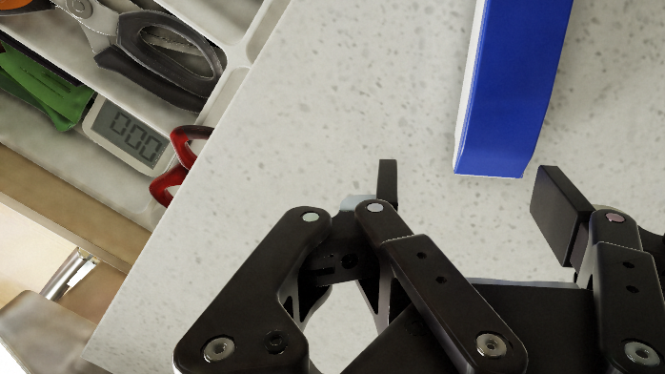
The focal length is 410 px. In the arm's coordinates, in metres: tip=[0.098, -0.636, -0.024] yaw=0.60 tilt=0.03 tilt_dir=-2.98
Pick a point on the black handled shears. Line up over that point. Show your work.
Black handled shears: pixel (164, 74)
Spot straight below the gripper: (449, 142)
Gap right in the picture ≈ -0.221 m
Gap up in the picture ≈ -0.002 m
Picture right, in the arm's axes = (cos(yaw), sin(yaw)) = (cos(0.60), sin(0.60)) = (0.825, 0.565)
Picture up, in the arm's axes = (-sin(yaw), cos(yaw)) = (-0.565, 0.825)
Move = gap right * picture right + gap up * picture up = -0.221 * (0.825, 0.565) + (-0.002) * (-0.565, 0.825) = (-0.181, -0.127) m
Goal = tip + move = (0.098, -0.636) + (-0.181, -0.127) = (-0.083, -0.763) m
Distance to move = sqrt((-0.181)^2 + (-0.127)^2) = 0.221 m
Lined up to begin with (within 0.02 m)? 0.221 >= 0.02, so no
